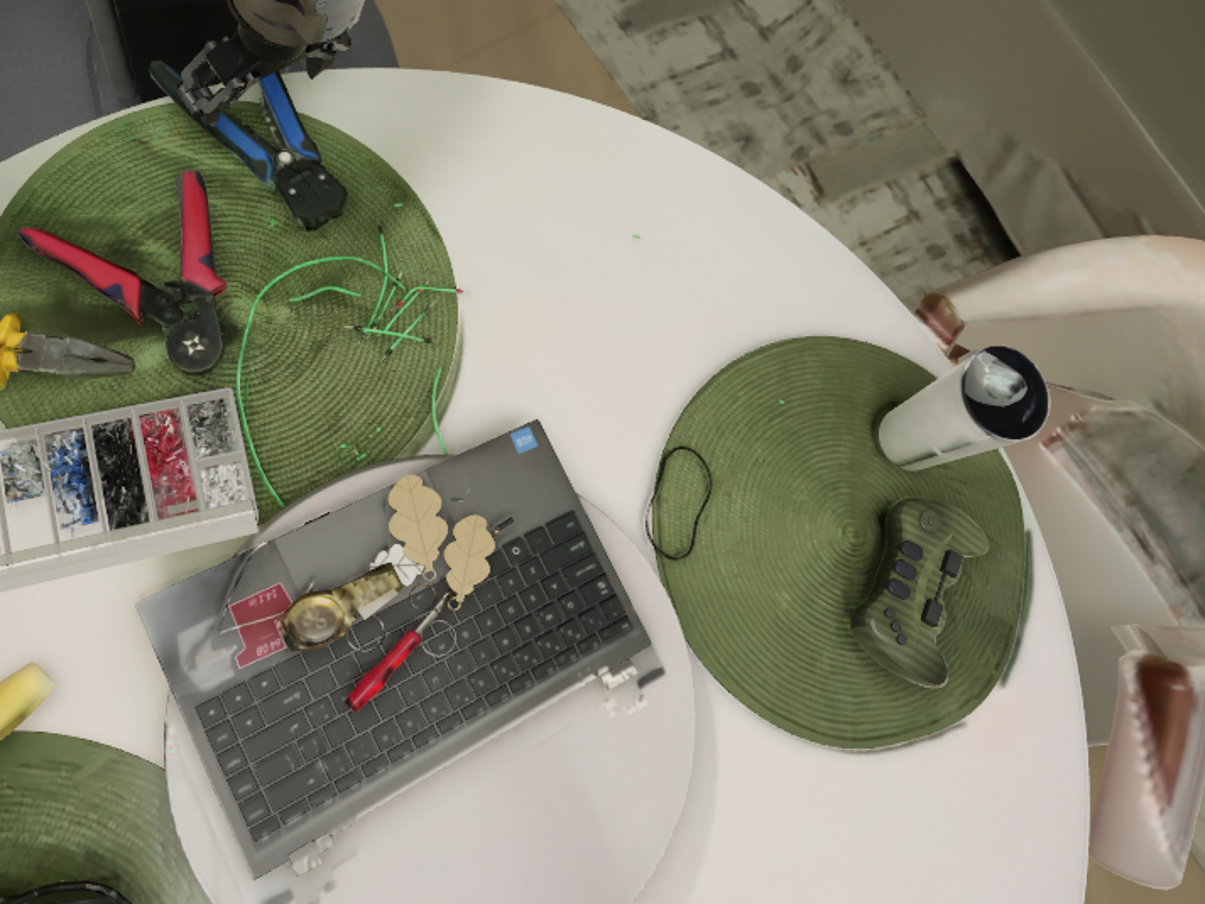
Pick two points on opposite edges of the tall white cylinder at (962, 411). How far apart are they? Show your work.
True size ≈ 7.6 cm
Edge pixels: (951, 370), (974, 454)
Apparent size = √((974 - 951)² + (454 - 370)²) = 87 px
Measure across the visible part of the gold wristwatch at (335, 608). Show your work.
True size ≈ 9.2 cm
Edge pixels: (284, 637), (397, 574)
Apparent size = √((397 - 284)² + (637 - 574)²) = 129 px
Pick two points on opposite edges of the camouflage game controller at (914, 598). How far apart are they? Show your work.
True size ≈ 16.0 cm
Edge pixels: (891, 672), (944, 503)
Apparent size = √((944 - 891)² + (672 - 503)²) = 177 px
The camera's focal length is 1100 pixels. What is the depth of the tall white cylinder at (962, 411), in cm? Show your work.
Distance from the camera = focal length · true size / apparent size = 1100 · 7.6 / 87 = 96.1 cm
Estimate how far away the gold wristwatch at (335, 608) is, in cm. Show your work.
Distance from the camera = focal length · true size / apparent size = 1100 · 9.2 / 129 = 78.4 cm
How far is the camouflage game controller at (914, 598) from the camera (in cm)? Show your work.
Distance from the camera = focal length · true size / apparent size = 1100 · 16.0 / 177 = 99.4 cm
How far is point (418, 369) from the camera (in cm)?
95.3
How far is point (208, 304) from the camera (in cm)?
90.3
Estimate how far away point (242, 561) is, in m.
0.826
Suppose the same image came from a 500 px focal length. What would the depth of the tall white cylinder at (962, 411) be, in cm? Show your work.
Distance from the camera = focal length · true size / apparent size = 500 · 7.6 / 87 = 43.7 cm
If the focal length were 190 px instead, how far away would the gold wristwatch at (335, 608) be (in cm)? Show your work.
Distance from the camera = focal length · true size / apparent size = 190 · 9.2 / 129 = 13.6 cm
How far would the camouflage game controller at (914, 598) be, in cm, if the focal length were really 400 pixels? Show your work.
Distance from the camera = focal length · true size / apparent size = 400 · 16.0 / 177 = 36.2 cm
